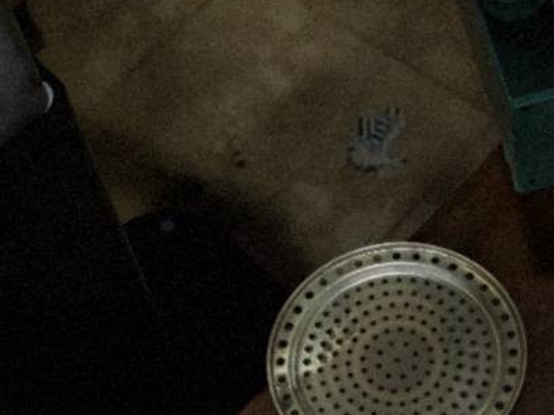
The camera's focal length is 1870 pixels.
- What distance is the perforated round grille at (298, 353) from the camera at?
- 1.25 m
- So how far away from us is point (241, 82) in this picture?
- 2.32 m
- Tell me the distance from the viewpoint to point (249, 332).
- 1.69 m
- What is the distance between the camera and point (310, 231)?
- 2.19 m
